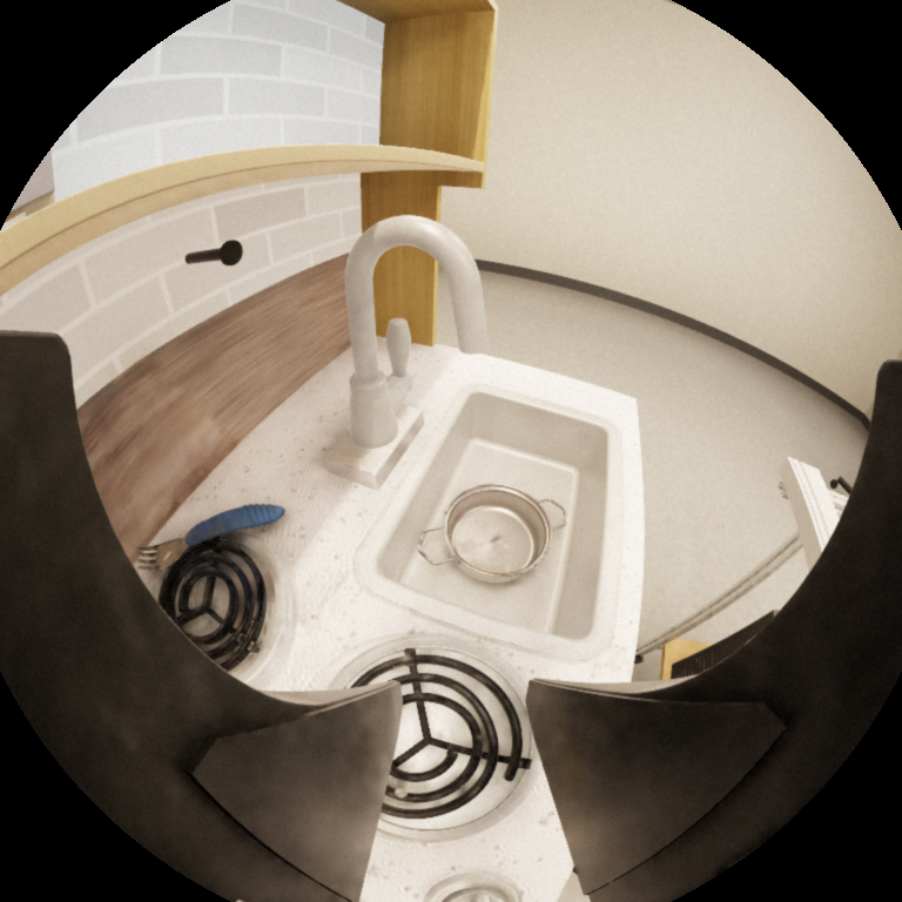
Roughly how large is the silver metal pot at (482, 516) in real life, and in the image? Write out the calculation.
Real size: about 9.8 cm
Opposite edges: (444, 516), (548, 549)
Size in pixels = sqrt((548 - 444)^2 + (549 - 516)^2) = 109 px
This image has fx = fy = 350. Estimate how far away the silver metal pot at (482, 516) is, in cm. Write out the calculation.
Distance = focal length * real size / size in pixels = 350 * 9.8 / 109 = 31.5 cm
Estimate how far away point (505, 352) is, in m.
1.713
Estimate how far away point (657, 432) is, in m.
1.331
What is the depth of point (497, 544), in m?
0.318
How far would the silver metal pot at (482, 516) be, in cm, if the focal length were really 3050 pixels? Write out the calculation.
Distance = focal length * real size / size in pixels = 3050 * 9.8 / 109 = 274.2 cm
